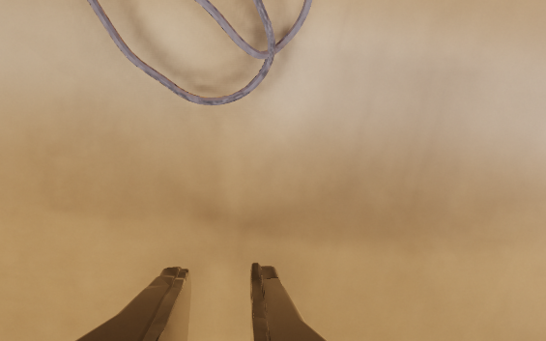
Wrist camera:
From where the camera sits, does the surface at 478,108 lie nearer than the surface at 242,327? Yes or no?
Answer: Yes.
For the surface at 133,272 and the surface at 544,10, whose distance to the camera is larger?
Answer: surface at 133,272
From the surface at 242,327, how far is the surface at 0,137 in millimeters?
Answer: 86
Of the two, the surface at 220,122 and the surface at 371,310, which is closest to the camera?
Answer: surface at 220,122
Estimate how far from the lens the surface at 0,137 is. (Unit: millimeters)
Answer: 155
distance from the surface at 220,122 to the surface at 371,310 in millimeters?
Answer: 73
